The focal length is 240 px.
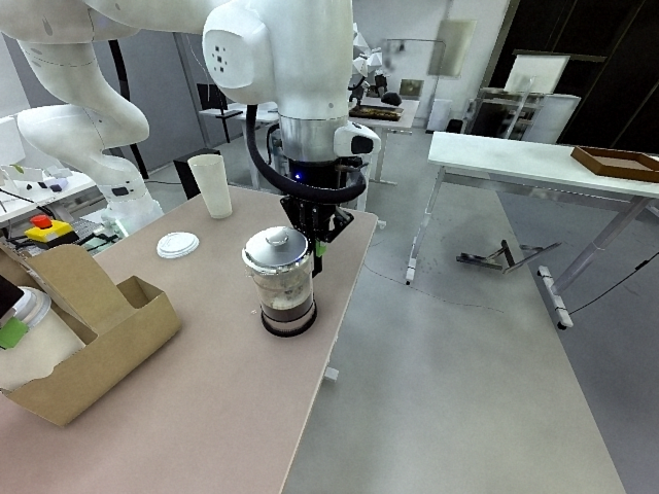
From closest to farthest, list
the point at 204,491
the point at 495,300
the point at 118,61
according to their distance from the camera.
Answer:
the point at 204,491, the point at 118,61, the point at 495,300

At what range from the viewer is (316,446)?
1.010m

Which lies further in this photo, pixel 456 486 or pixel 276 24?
pixel 456 486

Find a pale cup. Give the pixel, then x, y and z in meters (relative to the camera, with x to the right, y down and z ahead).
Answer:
[215, 203], at (-0.314, -0.121, 0.664)

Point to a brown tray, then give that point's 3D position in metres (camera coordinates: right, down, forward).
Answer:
(593, 160), at (1.187, -0.391, 1.082)

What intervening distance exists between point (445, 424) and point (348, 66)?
138.2 cm

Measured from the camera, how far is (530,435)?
3.470 ft

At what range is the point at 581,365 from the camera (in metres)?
1.306

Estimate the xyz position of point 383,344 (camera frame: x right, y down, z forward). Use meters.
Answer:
(0.308, 0.554, 1.371)

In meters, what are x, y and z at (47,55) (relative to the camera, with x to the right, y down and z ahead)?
(-0.535, -0.365, 0.457)

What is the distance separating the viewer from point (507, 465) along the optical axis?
97.8 cm

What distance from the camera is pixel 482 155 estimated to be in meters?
1.218

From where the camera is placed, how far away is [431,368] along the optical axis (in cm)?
127.1

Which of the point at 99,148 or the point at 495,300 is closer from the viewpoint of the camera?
the point at 99,148

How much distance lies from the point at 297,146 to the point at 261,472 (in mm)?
390

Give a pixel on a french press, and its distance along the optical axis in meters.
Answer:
(291, 318), 0.393 meters

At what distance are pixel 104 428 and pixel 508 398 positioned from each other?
1.527m

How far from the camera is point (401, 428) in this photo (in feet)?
3.495

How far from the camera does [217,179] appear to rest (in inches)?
24.74

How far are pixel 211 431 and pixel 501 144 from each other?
5.822ft

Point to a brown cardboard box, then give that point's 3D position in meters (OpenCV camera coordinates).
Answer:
(120, 316), at (-0.284, 0.095, 0.328)
